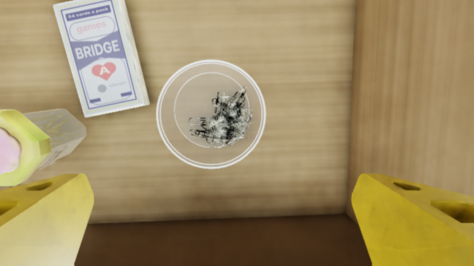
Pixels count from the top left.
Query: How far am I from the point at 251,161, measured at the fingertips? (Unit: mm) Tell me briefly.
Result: Approximately 171 mm.
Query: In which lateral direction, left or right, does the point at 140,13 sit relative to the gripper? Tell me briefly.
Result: left
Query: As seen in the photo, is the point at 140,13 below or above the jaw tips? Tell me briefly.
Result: In the photo, the point at 140,13 is above the jaw tips.
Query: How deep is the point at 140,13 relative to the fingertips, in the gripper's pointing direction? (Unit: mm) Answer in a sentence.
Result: The point at 140,13 is 191 mm ahead.
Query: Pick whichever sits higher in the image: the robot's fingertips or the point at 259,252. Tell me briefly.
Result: In the image, the robot's fingertips appear higher than the point at 259,252.
